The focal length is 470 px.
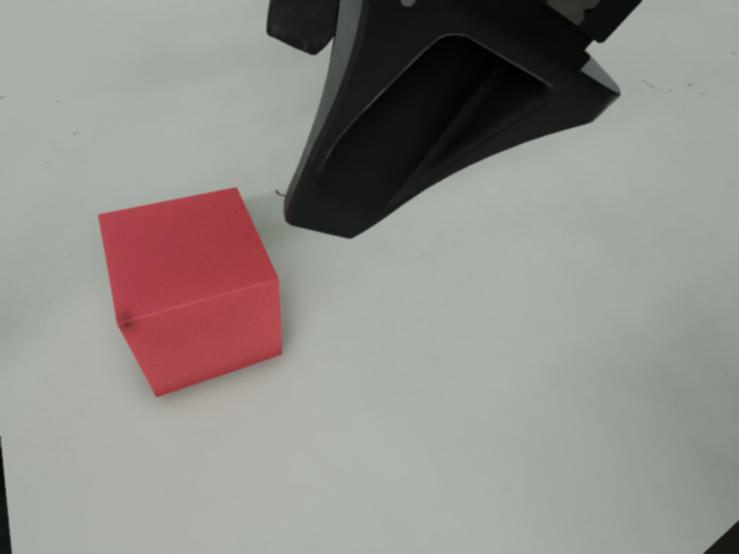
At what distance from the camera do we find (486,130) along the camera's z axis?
94 mm

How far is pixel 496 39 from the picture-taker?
69mm

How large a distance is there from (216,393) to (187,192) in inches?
4.73

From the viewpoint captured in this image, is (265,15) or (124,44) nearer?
(124,44)

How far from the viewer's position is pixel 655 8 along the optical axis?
53.2cm

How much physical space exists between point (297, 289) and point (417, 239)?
71 millimetres

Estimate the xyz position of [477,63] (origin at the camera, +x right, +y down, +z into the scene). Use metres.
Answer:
(0.021, -0.041, 0.091)

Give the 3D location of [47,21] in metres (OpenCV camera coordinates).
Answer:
(-0.241, -0.192, 0.353)

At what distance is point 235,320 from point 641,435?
16.6cm

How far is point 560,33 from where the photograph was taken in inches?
2.74

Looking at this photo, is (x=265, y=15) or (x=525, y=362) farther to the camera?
(x=265, y=15)

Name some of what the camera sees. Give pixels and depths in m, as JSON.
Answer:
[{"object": "red cube", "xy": [205, 264], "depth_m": 0.158}]

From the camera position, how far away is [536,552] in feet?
0.52

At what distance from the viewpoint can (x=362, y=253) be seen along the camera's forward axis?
237mm

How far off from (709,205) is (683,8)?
389mm

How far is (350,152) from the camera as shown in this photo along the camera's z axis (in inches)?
4.07

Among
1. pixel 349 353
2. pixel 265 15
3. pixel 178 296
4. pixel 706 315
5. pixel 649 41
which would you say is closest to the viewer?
pixel 178 296

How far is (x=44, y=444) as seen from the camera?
163 millimetres
